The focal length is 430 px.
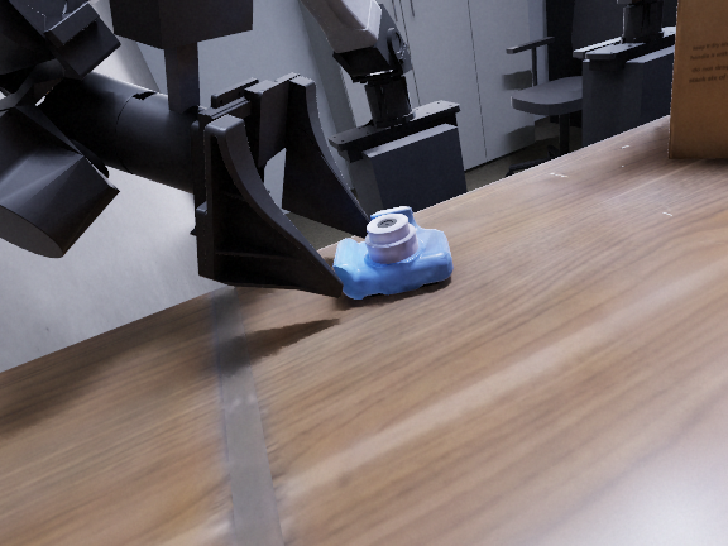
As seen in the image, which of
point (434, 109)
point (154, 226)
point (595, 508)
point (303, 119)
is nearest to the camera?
point (595, 508)

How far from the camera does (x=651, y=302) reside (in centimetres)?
22.5

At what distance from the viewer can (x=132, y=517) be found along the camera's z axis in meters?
0.208

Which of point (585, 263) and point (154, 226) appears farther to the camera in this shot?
point (154, 226)

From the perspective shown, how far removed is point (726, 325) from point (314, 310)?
24.2 cm

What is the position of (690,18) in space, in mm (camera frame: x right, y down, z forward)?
(245, -191, 301)

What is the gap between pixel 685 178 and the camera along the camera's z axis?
0.326 m

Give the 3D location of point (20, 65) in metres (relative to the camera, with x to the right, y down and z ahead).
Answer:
(-0.190, -0.116, 0.264)

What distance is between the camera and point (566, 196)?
1.160 feet

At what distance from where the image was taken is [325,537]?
0.172m

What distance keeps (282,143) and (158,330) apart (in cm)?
16.9

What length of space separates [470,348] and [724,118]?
293mm

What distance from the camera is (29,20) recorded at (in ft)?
0.765

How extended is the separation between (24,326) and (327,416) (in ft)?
1.501

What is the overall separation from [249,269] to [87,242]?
614 millimetres

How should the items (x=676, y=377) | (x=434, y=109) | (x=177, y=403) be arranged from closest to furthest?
1. (x=676, y=377)
2. (x=177, y=403)
3. (x=434, y=109)

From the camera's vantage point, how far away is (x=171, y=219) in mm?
1453

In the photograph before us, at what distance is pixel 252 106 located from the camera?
0.275m

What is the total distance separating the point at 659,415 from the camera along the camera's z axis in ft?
0.562

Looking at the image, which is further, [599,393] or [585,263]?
[585,263]

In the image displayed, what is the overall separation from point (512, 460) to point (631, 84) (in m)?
0.789

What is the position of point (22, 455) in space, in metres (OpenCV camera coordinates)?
(-0.191, 0.103, 0.266)

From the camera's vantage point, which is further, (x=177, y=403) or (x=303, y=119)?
(x=303, y=119)
